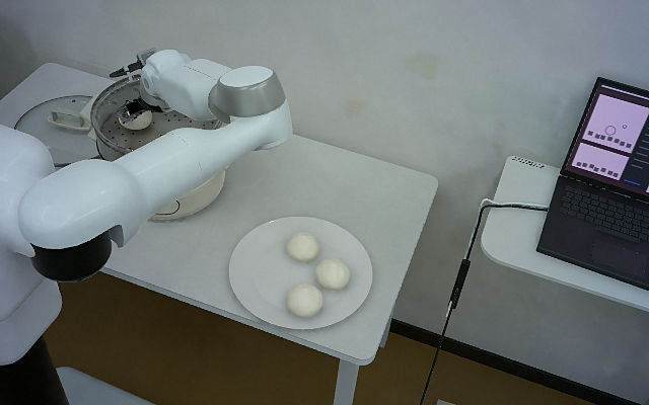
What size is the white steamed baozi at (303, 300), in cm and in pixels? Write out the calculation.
Actual span ≈ 7.3 cm
Endpoints: (287, 300), (322, 300)
Span in pixels = 322 - 287 = 35 px
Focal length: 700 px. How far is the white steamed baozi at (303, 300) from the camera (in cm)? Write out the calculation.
Depth = focal length * actual span / span in pixels = 700 * 7.3 / 35 = 146.0 cm
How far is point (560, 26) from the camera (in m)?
1.46
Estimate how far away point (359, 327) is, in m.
1.48
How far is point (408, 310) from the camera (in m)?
2.27
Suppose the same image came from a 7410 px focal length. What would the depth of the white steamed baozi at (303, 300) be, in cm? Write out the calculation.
Depth = focal length * actual span / span in pixels = 7410 * 7.3 / 35 = 1545.5 cm
